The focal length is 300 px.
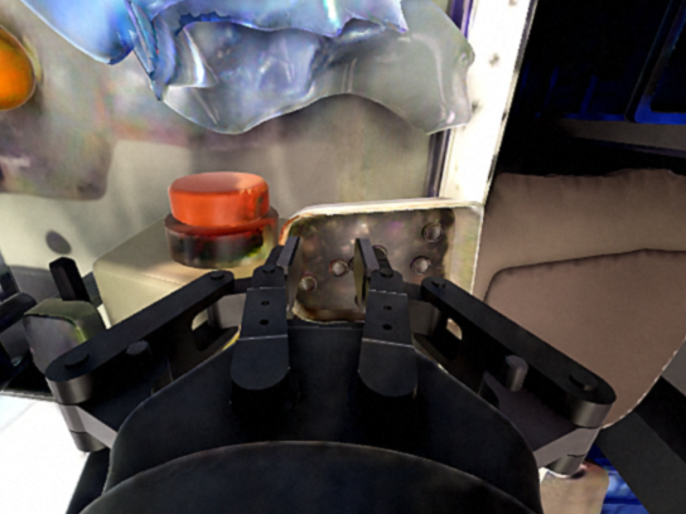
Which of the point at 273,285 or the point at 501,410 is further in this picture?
the point at 273,285

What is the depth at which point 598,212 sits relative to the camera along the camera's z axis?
440 millimetres

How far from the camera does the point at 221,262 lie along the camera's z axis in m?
0.199

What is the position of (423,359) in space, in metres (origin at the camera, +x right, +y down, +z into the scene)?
(0.020, 0.026, 0.081)

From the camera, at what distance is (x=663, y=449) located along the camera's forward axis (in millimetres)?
600

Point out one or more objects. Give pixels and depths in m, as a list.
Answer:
- blue crate (585,23): 0.704 m

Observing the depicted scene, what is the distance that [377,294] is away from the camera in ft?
0.316

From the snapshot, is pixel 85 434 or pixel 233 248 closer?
pixel 85 434

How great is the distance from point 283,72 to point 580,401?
0.223m

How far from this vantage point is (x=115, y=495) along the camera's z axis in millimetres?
31

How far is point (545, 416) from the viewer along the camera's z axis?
7.6cm

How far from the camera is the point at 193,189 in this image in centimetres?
18.8

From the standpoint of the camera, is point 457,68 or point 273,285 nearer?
point 273,285

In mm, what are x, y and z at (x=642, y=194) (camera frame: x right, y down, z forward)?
(399, -86, 438)

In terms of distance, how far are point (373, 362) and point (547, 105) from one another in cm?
100.7

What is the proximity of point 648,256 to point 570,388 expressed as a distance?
530 mm

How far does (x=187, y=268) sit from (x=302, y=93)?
0.496 feet

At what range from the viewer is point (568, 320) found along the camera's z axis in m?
0.499
